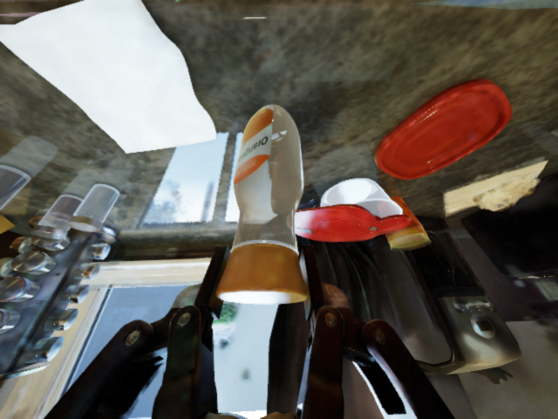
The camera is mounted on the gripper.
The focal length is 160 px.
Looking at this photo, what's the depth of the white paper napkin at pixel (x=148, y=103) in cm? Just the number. 21.3
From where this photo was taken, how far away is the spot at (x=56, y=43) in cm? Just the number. 16.4
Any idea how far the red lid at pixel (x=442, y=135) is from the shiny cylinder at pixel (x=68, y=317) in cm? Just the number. 88.3
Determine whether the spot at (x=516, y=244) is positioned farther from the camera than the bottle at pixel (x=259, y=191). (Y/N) Y
